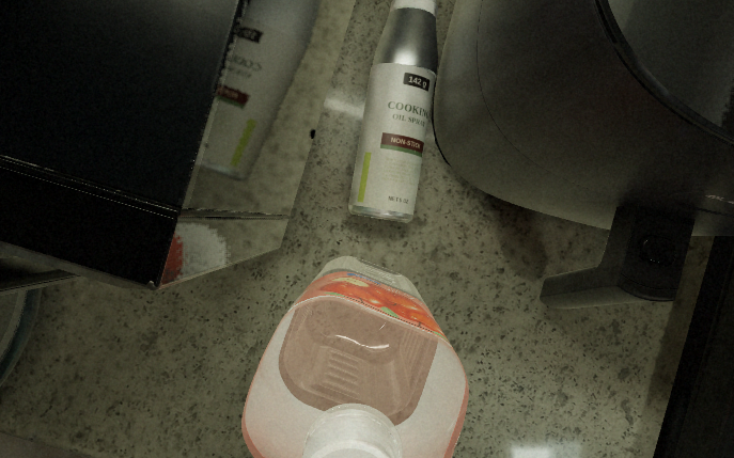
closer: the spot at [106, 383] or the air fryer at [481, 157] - the air fryer at [481, 157]
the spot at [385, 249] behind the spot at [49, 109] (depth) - 28 centimeters
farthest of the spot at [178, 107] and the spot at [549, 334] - the spot at [549, 334]
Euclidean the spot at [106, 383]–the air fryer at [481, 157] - 37 centimeters
